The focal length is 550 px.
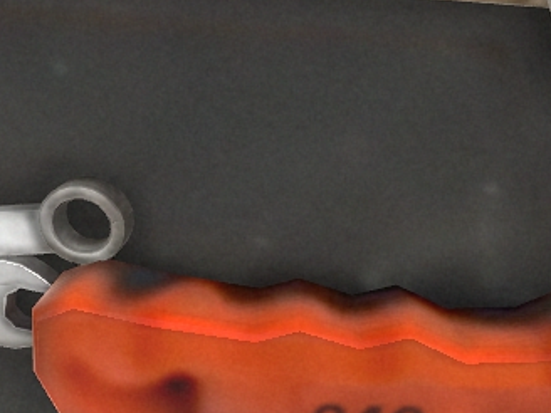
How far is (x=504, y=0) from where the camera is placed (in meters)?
0.082

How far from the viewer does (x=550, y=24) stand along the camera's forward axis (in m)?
0.090

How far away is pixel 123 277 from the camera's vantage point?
3.99 inches

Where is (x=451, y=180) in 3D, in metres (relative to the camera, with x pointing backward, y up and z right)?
(-0.101, 0.005, 0.034)

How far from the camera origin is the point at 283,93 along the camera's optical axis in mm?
98

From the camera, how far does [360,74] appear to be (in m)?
0.096

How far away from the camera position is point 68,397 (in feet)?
0.325

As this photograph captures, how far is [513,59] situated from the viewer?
93 millimetres

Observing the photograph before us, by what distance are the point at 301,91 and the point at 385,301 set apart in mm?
42

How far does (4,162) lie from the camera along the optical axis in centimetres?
10.6

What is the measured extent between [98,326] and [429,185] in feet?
0.209

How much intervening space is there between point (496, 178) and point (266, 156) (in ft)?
0.143

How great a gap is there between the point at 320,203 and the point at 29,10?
0.061 m

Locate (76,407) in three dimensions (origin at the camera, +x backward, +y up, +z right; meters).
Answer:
(-0.100, -0.035, -0.034)
